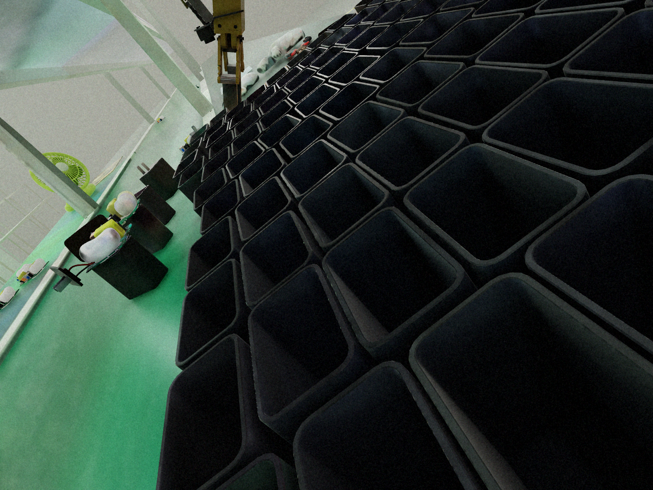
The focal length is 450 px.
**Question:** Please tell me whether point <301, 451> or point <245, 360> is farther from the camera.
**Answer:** point <245, 360>

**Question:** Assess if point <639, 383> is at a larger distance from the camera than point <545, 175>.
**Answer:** nope

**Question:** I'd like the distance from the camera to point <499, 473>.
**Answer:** 80 mm

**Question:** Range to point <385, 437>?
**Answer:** 108 mm

